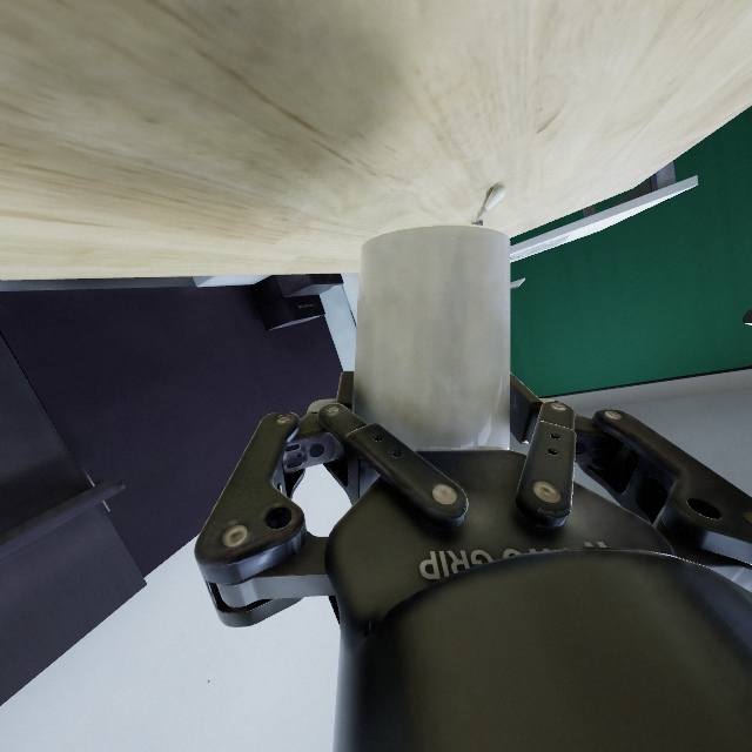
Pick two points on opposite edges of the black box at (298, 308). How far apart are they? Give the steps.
True size ≈ 22.4 cm
Opposite edges: (260, 318), (321, 302)
Size in the image = √((321 - 260)² + (318 - 302)²) = 63 px
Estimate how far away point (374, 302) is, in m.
0.12
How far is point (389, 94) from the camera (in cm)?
12.6
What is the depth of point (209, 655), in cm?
68.3
